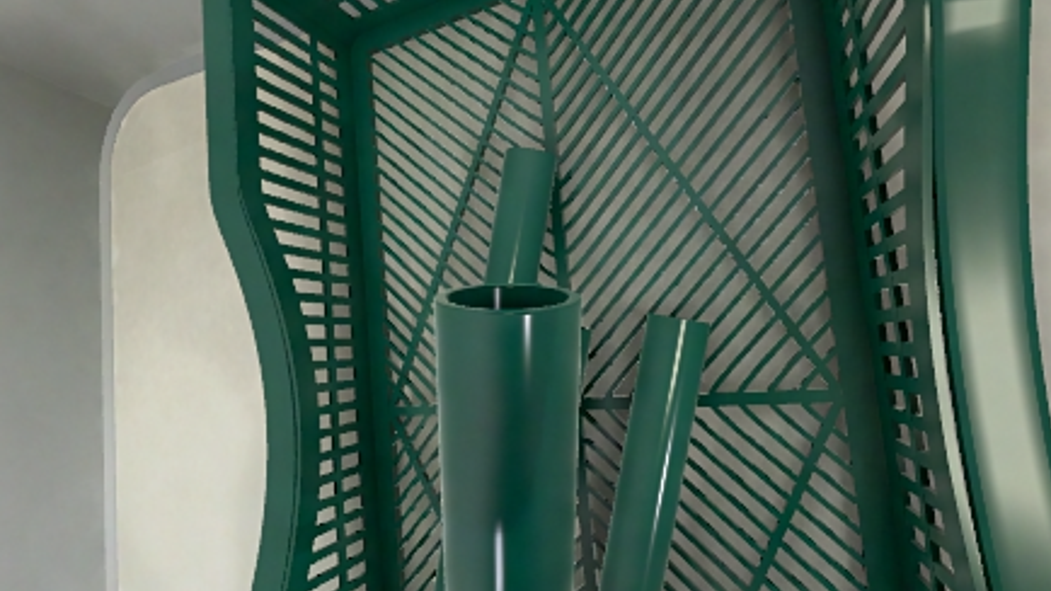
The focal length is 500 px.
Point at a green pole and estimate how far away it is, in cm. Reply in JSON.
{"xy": [502, 376], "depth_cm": 6.2}
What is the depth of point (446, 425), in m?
0.068
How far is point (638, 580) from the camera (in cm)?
16.0
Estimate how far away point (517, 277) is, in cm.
18.4
